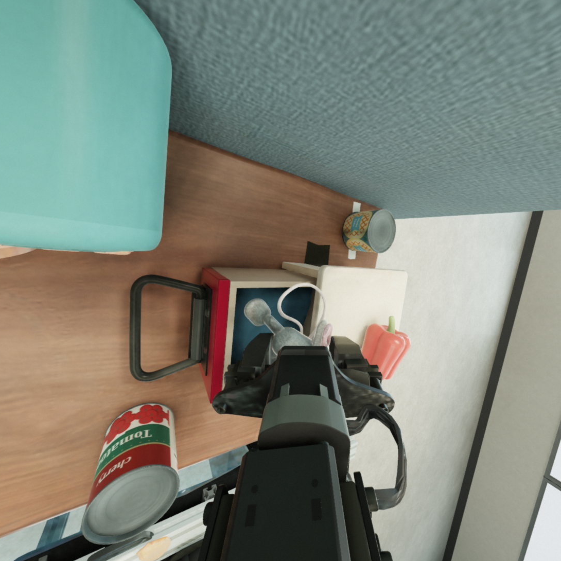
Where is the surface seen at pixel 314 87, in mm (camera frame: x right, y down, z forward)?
(23, -121, 132)

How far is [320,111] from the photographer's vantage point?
0.153 m

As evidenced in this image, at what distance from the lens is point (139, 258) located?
22.8 centimetres

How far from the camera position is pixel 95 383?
0.233 metres

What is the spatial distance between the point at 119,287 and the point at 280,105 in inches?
8.52

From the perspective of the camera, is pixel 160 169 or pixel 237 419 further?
pixel 237 419

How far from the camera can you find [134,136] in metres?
0.100

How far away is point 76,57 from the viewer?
82mm

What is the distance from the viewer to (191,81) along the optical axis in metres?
0.149

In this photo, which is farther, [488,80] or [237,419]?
[237,419]

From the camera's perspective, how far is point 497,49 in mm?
87

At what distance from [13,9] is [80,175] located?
47 mm

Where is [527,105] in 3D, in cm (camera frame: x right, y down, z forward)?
(14.4, -10.1, 11.1)

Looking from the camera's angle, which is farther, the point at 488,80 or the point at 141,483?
the point at 141,483

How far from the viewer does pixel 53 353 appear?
214mm

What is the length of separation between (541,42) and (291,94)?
0.400 ft

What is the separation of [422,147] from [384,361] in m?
0.205

